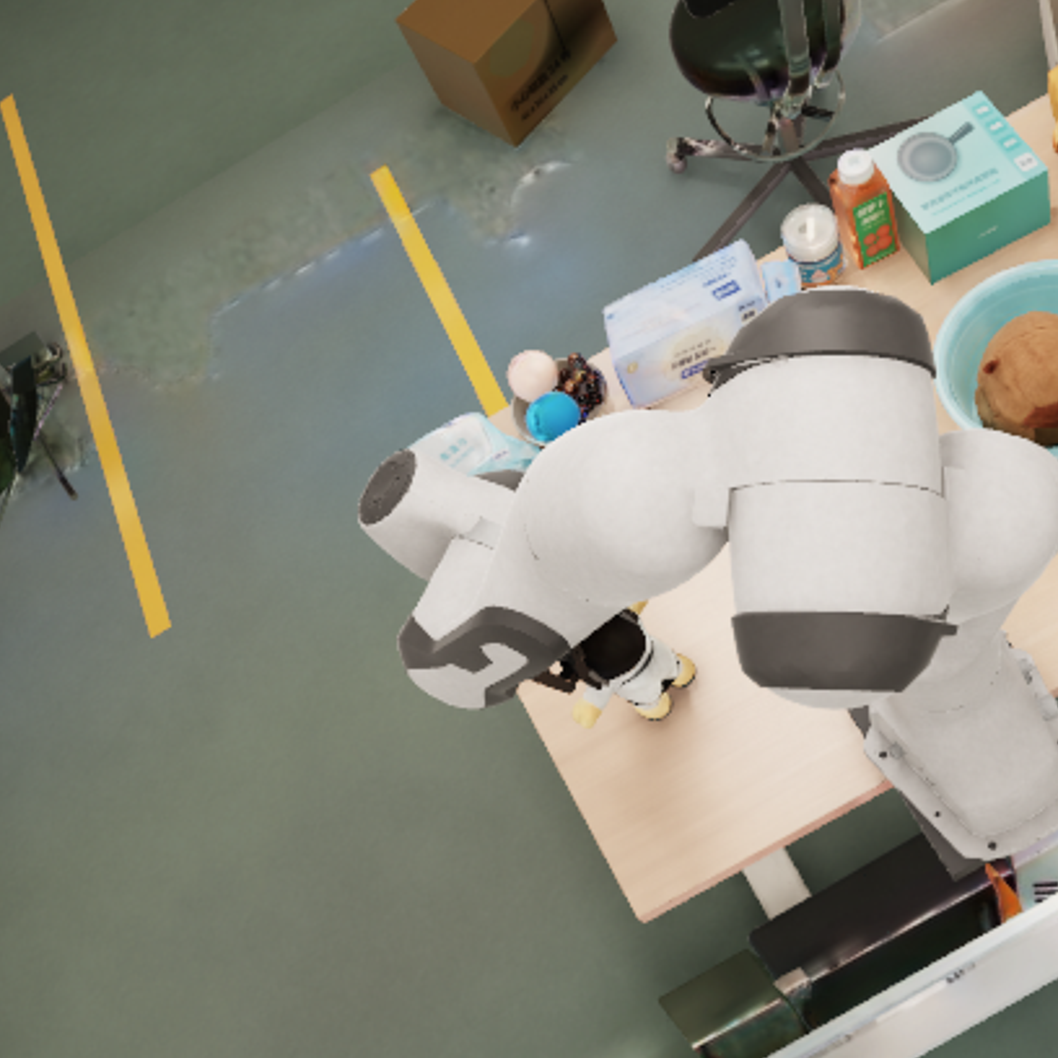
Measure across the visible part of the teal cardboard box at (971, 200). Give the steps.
True span ~ 17.3 cm
Endpoints: (928, 119), (998, 250)
Span in pixels = sqrt((998 - 928)**2 + (250 - 119)**2) = 149 px
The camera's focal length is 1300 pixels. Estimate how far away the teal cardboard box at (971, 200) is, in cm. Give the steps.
Distance = focal length * true span / span in pixels = 1300 * 17.3 / 149 = 150.9 cm
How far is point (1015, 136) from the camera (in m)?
1.47
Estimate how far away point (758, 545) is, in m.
0.64
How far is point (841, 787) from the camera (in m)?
1.29
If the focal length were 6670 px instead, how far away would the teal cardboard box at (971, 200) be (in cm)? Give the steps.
Distance = focal length * true span / span in pixels = 6670 * 17.3 / 149 = 774.4 cm
